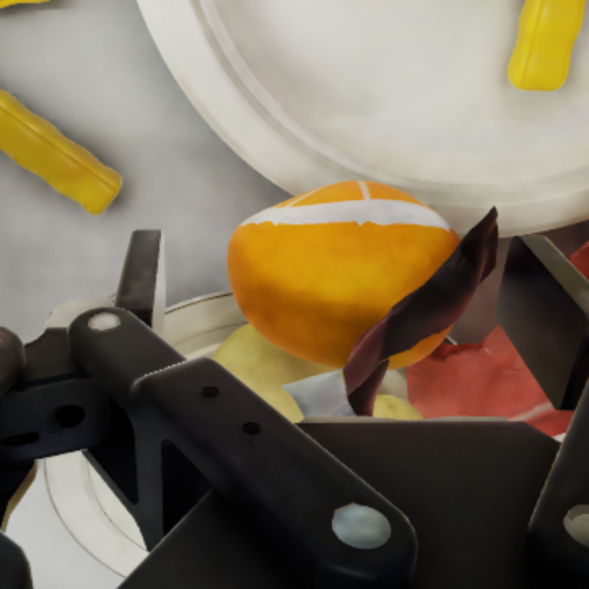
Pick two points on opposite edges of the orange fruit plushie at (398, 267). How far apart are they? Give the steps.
Actual size ≈ 5.8 cm
Endpoints: (267, 339), (497, 214)
Size in the image = √((497 − 267)² + (339 − 214)²) = 262 px
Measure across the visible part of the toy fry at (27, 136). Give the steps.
Actual size ≈ 1.3 cm
Endpoints: (12, 159), (40, 118)
Size in the image = √((40 − 12)² + (159 − 118)²) = 50 px
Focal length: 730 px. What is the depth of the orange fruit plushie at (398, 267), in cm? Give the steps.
Distance = focal length × actual size ÷ size in the image = 730 × 5.8 ÷ 262 = 16.2 cm
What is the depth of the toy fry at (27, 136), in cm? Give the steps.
Distance = focal length × actual size ÷ size in the image = 730 × 1.3 ÷ 50 = 19.0 cm
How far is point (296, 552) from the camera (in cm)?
7.6
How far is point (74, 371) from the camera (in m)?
0.12
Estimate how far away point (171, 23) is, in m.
0.16
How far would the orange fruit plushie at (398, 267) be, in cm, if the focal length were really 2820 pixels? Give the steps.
Distance = focal length × actual size ÷ size in the image = 2820 × 5.8 ÷ 262 = 62.4 cm
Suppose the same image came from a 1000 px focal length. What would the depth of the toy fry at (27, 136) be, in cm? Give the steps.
Distance = focal length × actual size ÷ size in the image = 1000 × 1.3 ÷ 50 = 26.0 cm
